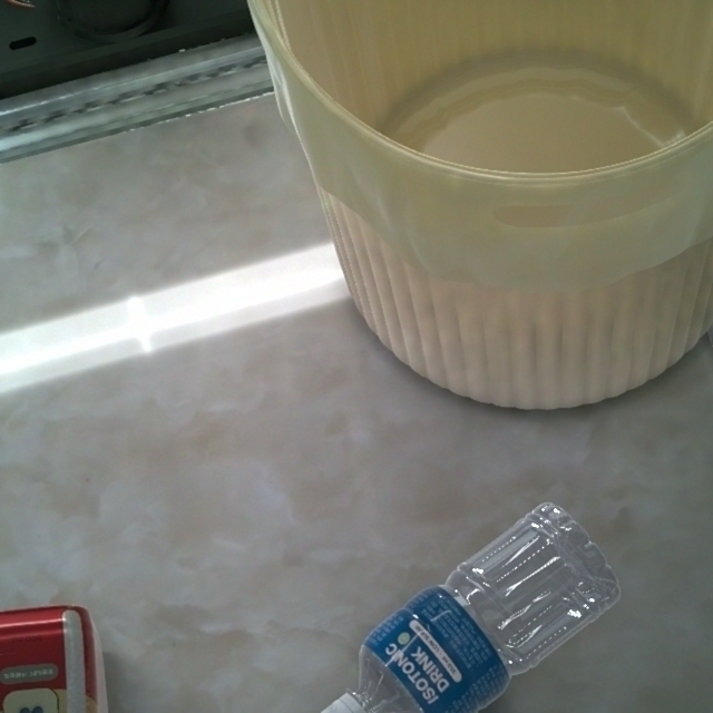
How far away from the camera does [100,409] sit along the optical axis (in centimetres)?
151.2

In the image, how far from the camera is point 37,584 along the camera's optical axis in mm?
1474

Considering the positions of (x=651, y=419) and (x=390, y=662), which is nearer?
(x=390, y=662)

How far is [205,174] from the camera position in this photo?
5.136 ft

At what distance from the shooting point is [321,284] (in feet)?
5.031

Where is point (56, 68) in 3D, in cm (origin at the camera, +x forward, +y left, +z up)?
(158.8, 16.8, 16.1)

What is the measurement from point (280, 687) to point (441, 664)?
0.344 ft

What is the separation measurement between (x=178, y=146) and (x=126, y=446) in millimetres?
180

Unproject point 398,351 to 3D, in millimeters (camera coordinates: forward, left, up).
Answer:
(1493, -22, 3)

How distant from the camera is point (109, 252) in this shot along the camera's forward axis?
1550mm

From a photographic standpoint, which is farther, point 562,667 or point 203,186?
point 203,186

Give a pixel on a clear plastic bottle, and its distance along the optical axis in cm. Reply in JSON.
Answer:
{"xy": [525, 606], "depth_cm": 138.9}

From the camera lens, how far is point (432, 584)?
1460 millimetres

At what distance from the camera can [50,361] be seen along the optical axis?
5.003ft

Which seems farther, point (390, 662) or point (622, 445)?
point (622, 445)

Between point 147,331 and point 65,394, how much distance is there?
5.6 centimetres

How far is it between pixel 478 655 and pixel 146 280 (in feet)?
0.988

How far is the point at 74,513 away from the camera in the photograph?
1488 mm
